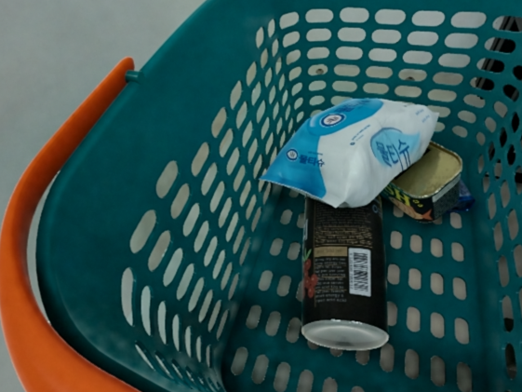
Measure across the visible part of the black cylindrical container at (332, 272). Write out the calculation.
Real size ≈ 6.1 cm
Opposite edges: (302, 274), (385, 270)
Size in the image = √((385 - 302)² + (274 - 270)²) = 83 px
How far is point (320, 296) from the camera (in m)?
0.23
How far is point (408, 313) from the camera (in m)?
0.28
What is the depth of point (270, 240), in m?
0.33
